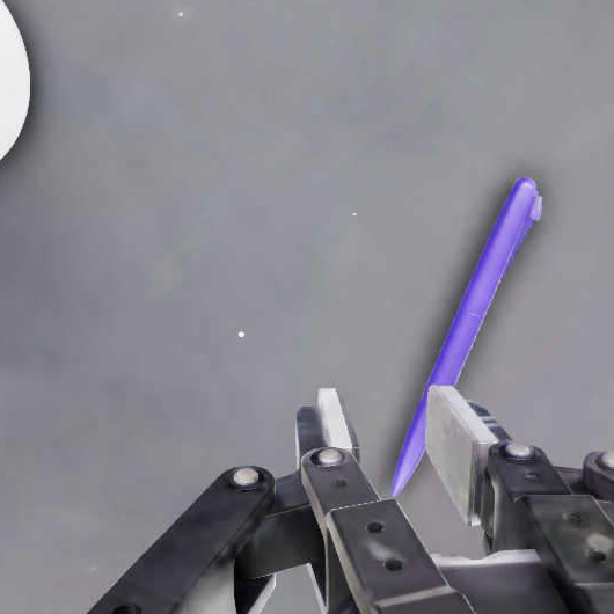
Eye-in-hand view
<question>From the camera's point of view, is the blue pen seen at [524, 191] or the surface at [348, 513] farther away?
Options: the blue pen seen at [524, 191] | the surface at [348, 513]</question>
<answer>the blue pen seen at [524, 191]</answer>
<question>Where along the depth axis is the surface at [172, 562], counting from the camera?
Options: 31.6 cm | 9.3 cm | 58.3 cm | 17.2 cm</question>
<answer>9.3 cm</answer>
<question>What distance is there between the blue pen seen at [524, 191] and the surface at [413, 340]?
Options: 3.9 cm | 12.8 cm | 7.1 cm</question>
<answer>7.1 cm</answer>
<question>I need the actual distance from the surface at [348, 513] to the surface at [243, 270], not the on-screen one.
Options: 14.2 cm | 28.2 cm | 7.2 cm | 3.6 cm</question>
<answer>14.2 cm</answer>
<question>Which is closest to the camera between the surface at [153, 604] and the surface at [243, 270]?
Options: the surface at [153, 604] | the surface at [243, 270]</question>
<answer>the surface at [153, 604]</answer>
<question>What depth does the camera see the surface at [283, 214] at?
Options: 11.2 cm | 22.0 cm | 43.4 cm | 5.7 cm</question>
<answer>22.0 cm</answer>
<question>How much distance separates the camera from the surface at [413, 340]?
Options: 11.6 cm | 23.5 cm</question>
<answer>23.5 cm</answer>
